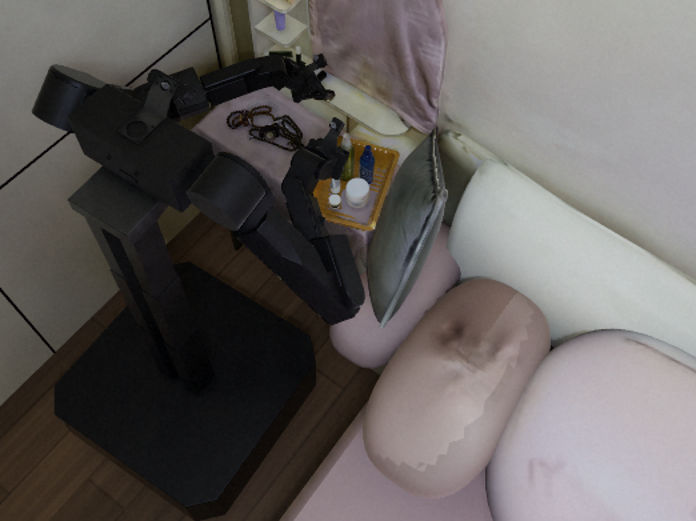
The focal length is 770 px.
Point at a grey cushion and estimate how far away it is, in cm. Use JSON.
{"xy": [426, 195], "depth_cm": 183.9}
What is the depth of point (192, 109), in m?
1.915
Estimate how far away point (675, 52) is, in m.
1.540
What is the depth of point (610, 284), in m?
1.934
